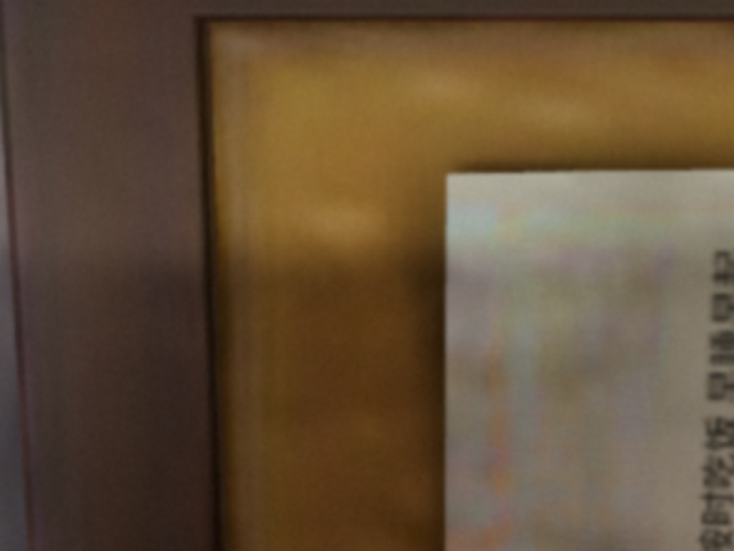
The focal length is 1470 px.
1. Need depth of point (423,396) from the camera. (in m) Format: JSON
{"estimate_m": 0.192}
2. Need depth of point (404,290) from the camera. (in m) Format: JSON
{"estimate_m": 0.190}
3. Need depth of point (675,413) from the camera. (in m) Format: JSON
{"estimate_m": 0.186}
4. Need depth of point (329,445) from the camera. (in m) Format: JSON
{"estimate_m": 0.194}
